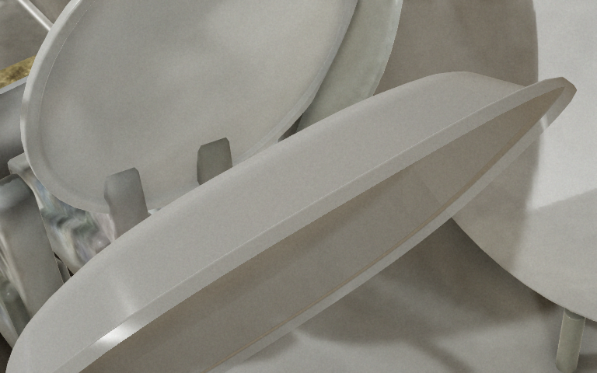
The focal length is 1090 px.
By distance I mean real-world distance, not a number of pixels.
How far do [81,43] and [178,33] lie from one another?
0.036 meters

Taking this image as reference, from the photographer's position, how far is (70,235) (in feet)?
1.410

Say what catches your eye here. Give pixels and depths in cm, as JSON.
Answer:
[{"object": "bowl", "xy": [420, 167], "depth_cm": 38.8}]

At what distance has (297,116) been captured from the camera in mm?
421

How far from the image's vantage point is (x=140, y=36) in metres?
0.338

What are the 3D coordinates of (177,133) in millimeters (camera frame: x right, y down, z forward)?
(-43, -19, 385)

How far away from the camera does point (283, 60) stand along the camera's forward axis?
0.393m

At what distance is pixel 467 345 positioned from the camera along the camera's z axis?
42.5 centimetres

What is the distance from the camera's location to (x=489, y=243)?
42.5 centimetres

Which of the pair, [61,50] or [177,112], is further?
[177,112]

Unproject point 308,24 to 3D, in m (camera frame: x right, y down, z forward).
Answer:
(0.003, -0.057, 0.387)

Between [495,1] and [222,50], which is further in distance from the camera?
[495,1]

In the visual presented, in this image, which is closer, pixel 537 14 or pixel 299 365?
pixel 537 14

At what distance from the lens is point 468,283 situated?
447 millimetres

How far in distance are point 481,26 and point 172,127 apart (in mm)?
123

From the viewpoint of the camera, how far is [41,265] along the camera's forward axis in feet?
1.248

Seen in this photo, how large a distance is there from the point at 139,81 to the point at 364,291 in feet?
0.475

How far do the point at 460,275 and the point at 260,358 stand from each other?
90 mm
